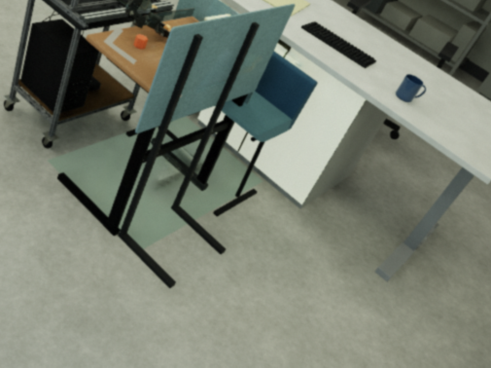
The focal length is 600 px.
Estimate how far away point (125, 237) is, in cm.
235.7
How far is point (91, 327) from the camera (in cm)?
201.1
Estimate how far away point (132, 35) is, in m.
2.26
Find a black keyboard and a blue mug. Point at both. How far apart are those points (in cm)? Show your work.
Black keyboard: at (363, 58), depth ≈ 270.8 cm
Blue mug: at (405, 91), depth ≈ 251.4 cm
Gap across the image ≈ 20.4 cm
Depth gap = 270.8 - 251.4 = 19.4 cm
Total distance = √(gap across the image² + depth gap²) = √(20.4² + 19.4²) = 28.2 cm
